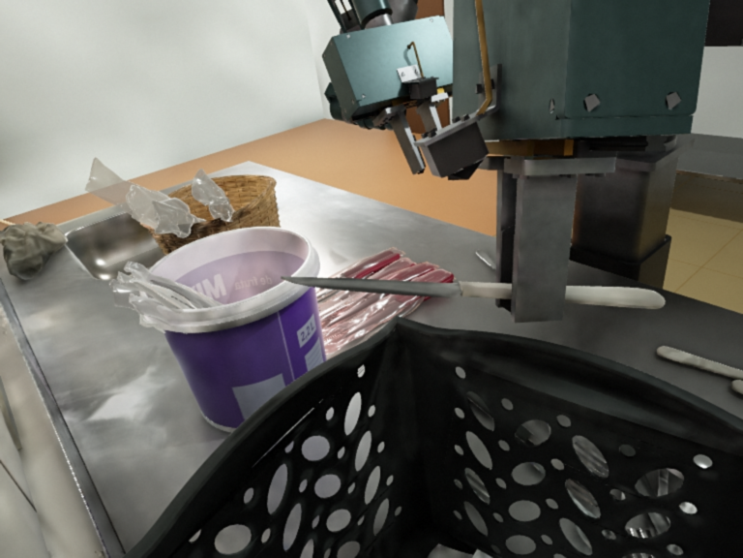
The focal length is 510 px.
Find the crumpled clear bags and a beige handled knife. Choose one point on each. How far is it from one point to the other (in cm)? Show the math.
Crumpled clear bags: pixel (162, 219), depth ≈ 72.9 cm
Beige handled knife: pixel (419, 290), depth ≈ 24.4 cm
Difference in the image plane ≈ 33.4 cm
Depth difference = 72.9 − 24.4 = 48.5 cm
Distance = √(difference in the image plane² + depth difference²) = √(33.4² + 48.5²) = 58.9 cm
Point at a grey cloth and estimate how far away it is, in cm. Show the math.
Pixel: (31, 241)
Edge pixels: (4, 255), (67, 241)
Size in the image = √((67 − 4)² + (255 − 241)²) = 65 px
True size ≈ 13.0 cm
Depth = focal length × true size / size in the image = 510 × 13.0 / 65 = 102.0 cm
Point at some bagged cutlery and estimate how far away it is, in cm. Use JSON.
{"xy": [149, 308], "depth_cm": 46.7}
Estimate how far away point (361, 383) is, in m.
0.345
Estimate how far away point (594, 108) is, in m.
0.161
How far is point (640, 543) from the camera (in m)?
0.301
